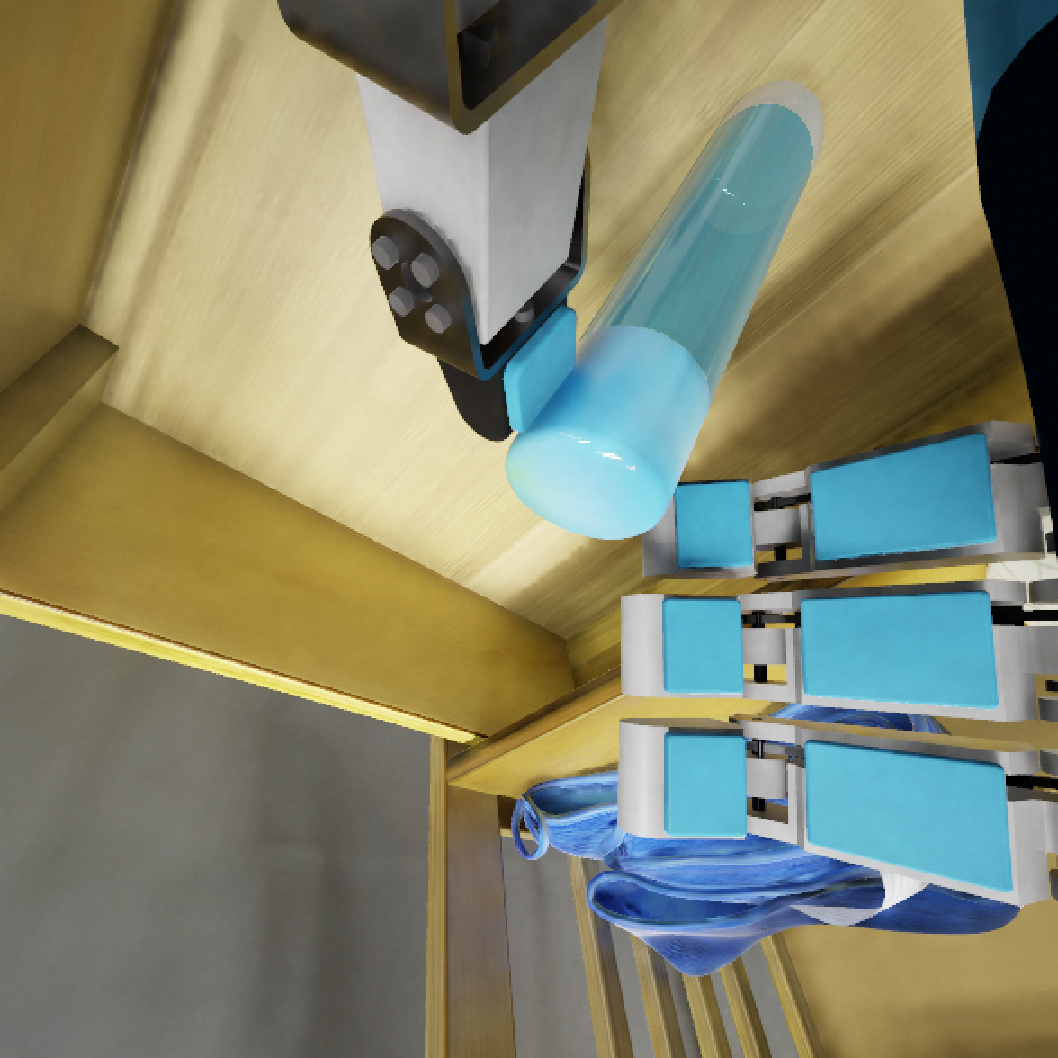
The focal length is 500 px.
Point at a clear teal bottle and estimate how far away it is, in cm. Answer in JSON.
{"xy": [751, 188], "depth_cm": 12.4}
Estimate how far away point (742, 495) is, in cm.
12.6
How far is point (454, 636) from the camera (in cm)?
29.4
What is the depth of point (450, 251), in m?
0.071
